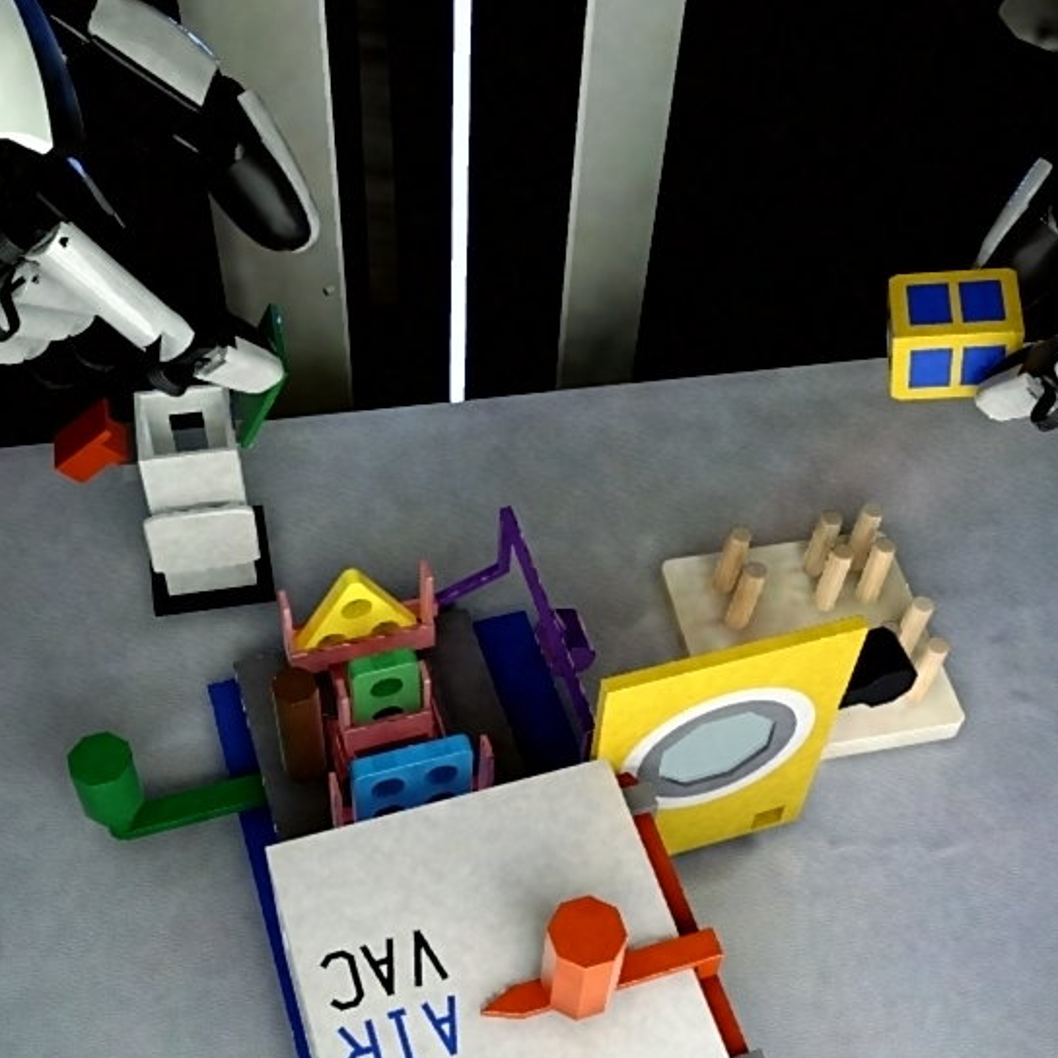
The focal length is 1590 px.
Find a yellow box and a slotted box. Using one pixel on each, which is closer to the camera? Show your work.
Yellow box: at (950, 337), depth ≈ 51.7 cm
Slotted box: at (195, 529), depth ≈ 64.7 cm
Depths: 51.7 < 64.7
Answer: yellow box
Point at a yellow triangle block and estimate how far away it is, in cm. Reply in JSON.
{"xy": [366, 621], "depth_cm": 63.0}
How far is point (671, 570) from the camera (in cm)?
71.0
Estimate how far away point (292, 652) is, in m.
0.63
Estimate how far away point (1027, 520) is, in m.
0.76
